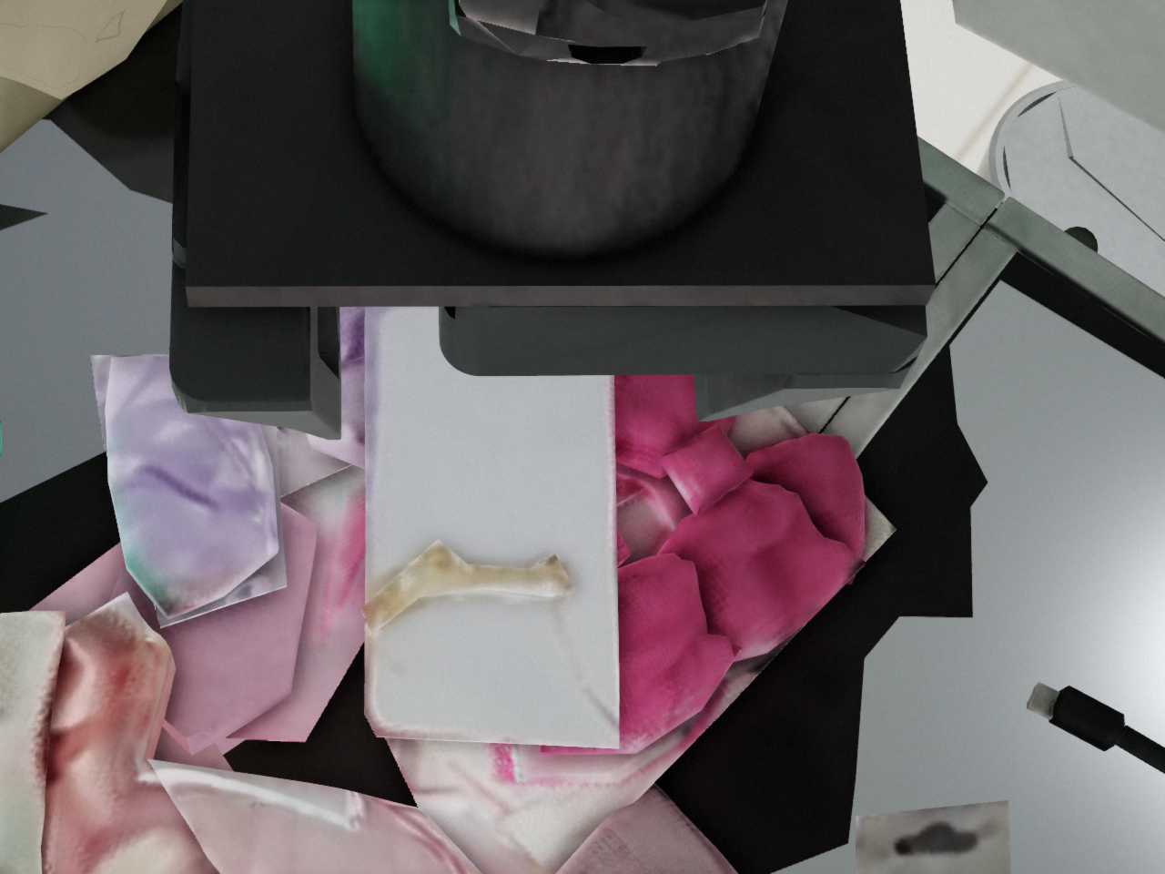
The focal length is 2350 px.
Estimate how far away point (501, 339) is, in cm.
33.2
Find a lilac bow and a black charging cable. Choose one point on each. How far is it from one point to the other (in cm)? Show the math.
Lilac bow: pixel (207, 509), depth ≈ 47.1 cm
Black charging cable: pixel (1094, 713), depth ≈ 50.5 cm
Offset in the image plane ≈ 19.1 cm
Depth offset = 50.5 − 47.1 = 3.4 cm
Distance = √(offset in the image plane² + depth offset²) = √(19.1² + 3.4²) = 19.4 cm
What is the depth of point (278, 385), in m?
0.340
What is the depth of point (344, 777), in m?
0.495
